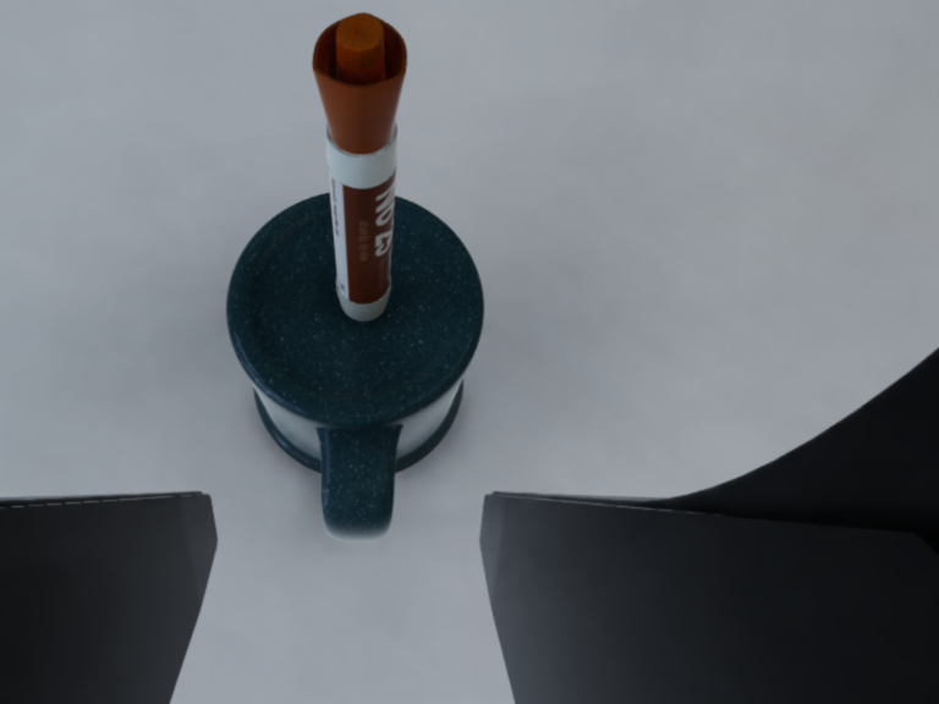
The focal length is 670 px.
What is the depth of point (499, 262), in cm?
36.2
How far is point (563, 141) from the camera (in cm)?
38.9
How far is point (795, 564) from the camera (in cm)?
3.5
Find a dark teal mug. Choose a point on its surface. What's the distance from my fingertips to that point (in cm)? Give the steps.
Where the fingertips would meet: at (347, 515), depth ≈ 11.6 cm
Dark teal mug: at (408, 392), depth ≈ 23.8 cm
Forward = object depth - fingertip depth = 23.8 - 11.6 = 12.2 cm
Right of the fingertips ≈ 1.7 cm
Down from the fingertips ≈ -1.4 cm
Distance = √(forward² + right² + down²) = √(12.2² + 1.7² + (-1.4)²) = 12.4 cm
